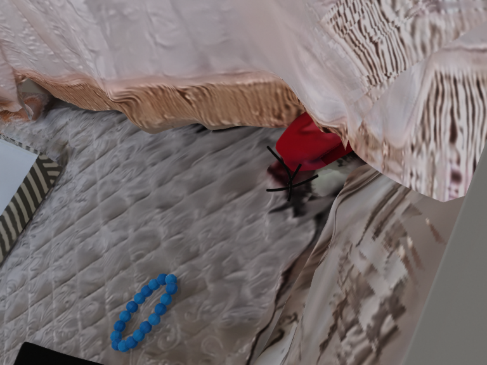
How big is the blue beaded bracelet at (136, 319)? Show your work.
Physical span: about 8.1 cm
Endpoints: (111, 347), (176, 277)
Span in pixels = sqrt((176 - 111)^2 + (347 - 277)^2) = 96 px
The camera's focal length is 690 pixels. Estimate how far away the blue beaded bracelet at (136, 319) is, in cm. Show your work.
Distance from the camera = focal length * physical span / span in pixels = 690 * 8.1 / 96 = 58.2 cm
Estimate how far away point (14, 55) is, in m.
0.756
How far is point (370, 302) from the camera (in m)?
0.377
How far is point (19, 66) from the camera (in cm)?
77.2
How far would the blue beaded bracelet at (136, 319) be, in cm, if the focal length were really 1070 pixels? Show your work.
Distance from the camera = focal length * physical span / span in pixels = 1070 * 8.1 / 96 = 90.3 cm
